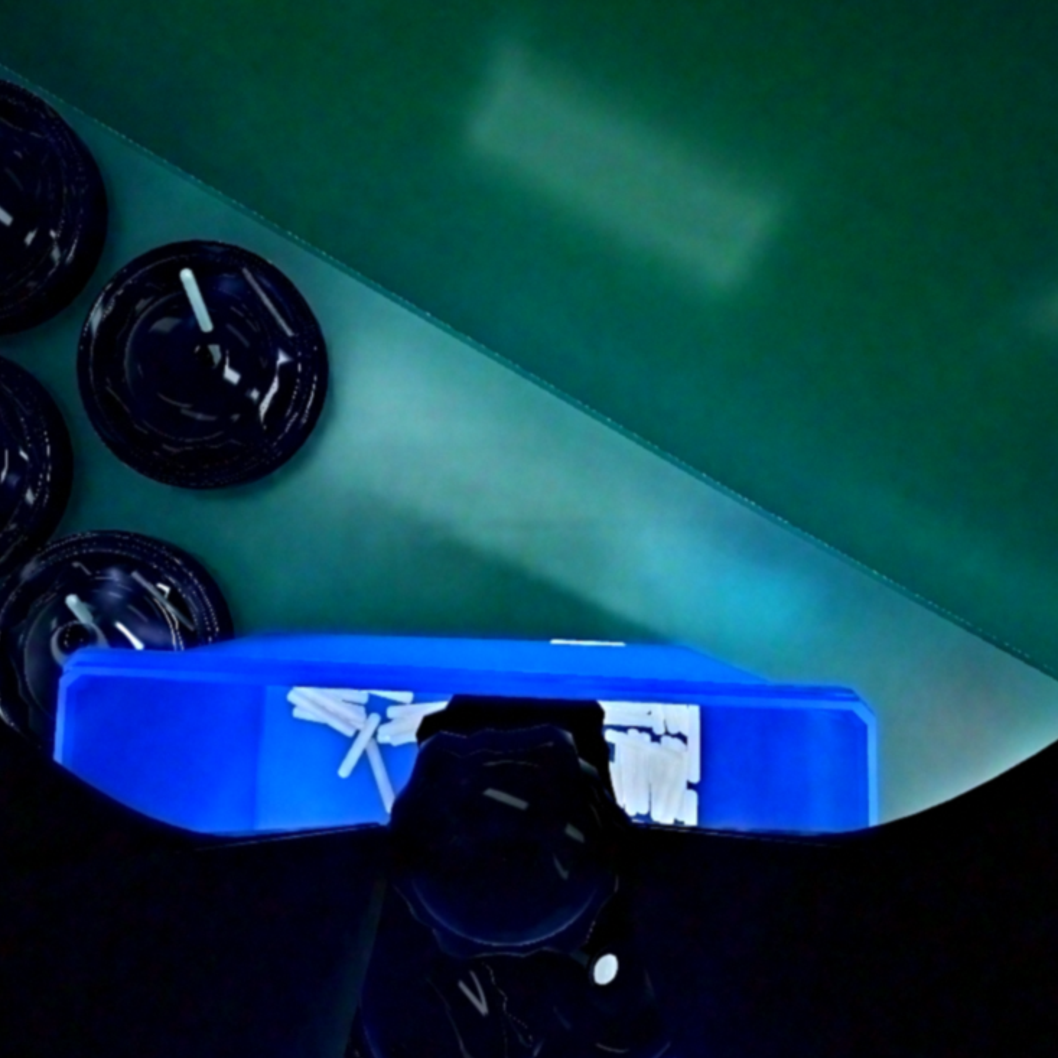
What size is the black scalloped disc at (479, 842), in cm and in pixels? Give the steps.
Real size ≈ 4.5 cm
Endpoints: (384, 847), (627, 836)
Apparent size = sqrt((627 - 384)^2 + (847 - 836)^2) = 243 px
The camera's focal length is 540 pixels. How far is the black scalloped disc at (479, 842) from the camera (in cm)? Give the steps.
Distance from the camera = focal length * real size / apparent size = 540 * 4.5 / 243 = 10.0 cm
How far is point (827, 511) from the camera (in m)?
0.168
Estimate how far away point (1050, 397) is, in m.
0.168
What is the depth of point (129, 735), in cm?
8.8
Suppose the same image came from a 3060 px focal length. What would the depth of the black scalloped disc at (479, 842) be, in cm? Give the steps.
Distance from the camera = focal length * real size / apparent size = 3060 * 4.5 / 243 = 56.7 cm
